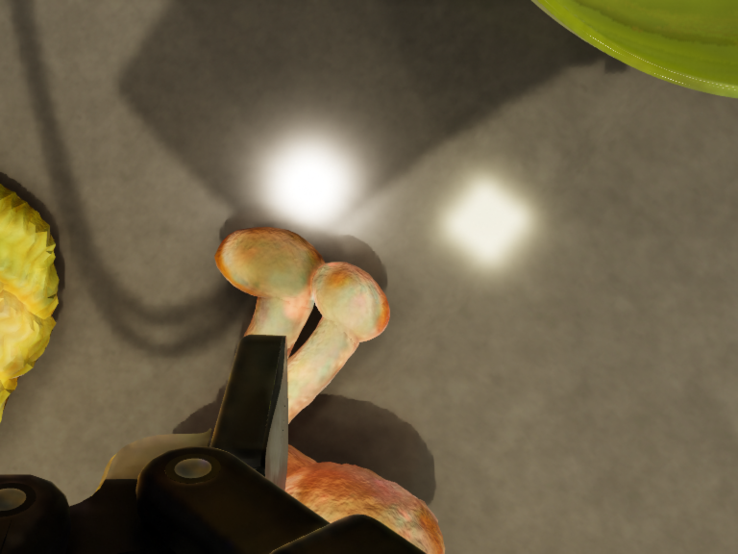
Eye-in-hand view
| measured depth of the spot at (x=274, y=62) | 339 mm |
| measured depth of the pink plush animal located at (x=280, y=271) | 328 mm |
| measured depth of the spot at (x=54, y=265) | 344 mm |
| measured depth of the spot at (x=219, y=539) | 99 mm |
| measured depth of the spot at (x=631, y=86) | 347 mm |
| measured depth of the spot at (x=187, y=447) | 115 mm |
